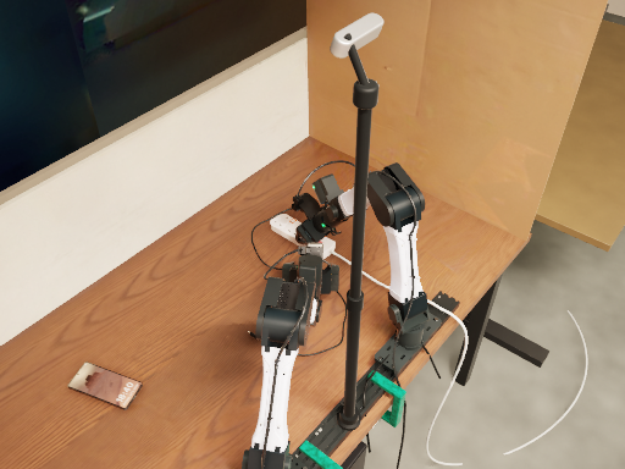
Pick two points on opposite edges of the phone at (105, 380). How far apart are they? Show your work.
Real size ≈ 7.6 cm
Opposite edges: (99, 400), (110, 370)
Size in the image = sqrt((110 - 99)^2 + (400 - 370)^2) = 32 px
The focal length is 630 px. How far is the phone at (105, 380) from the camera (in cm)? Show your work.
Distance from the camera = focal length * real size / size in the image = 630 * 7.6 / 32 = 149.6 cm
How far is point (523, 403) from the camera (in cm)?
230.4
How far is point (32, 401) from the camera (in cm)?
145.0
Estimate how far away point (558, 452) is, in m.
2.17
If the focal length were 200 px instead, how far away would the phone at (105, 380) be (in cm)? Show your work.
Distance from the camera = focal length * real size / size in the image = 200 * 7.6 / 32 = 47.5 cm
